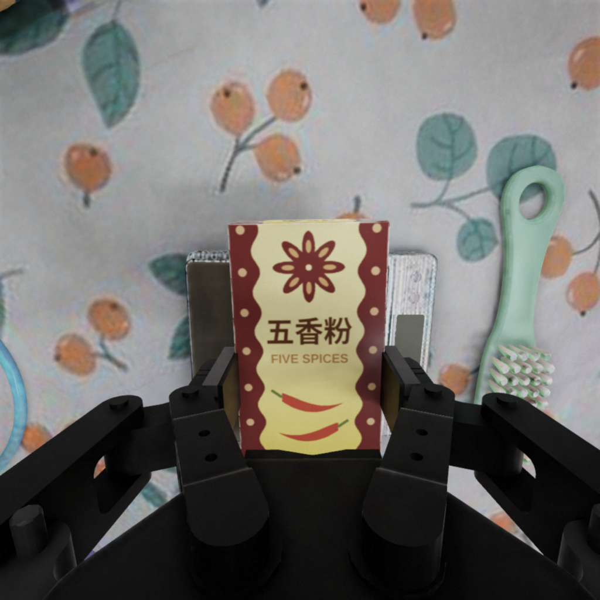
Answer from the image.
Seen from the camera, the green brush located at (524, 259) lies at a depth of 0.197m.
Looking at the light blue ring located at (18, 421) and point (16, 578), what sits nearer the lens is point (16, 578).
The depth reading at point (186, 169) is 0.189m.
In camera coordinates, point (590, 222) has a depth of 0.198m.
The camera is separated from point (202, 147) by 0.187m.
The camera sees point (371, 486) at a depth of 0.064m.
